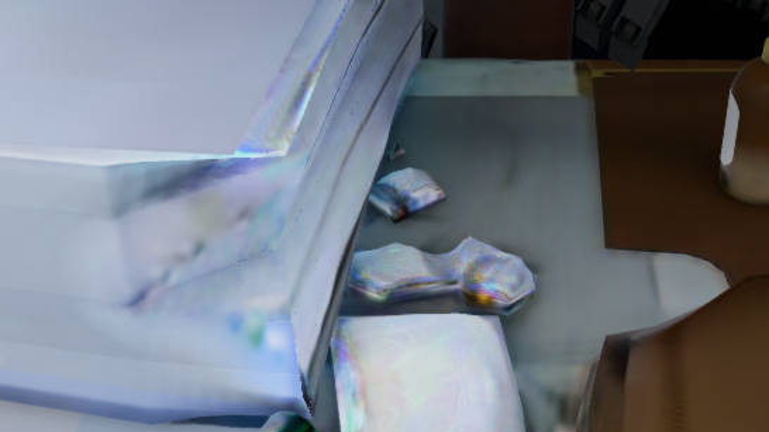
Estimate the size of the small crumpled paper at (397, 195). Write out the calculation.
Physical size ≈ 5.4 cm
Endpoints: (376, 206), (433, 179)
Apparent size = √((433 − 376)² + (206 − 179)²) = 63 px
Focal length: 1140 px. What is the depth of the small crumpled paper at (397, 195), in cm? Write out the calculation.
Distance = focal length × physical size / apparent size = 1140 × 5.4 / 63 = 97.7 cm
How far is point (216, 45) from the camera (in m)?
0.742
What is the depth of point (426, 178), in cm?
94.5
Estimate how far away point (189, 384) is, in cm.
71.7
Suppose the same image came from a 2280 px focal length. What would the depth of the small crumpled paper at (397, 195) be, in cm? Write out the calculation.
Distance = focal length × physical size / apparent size = 2280 × 5.4 / 63 = 195.4 cm
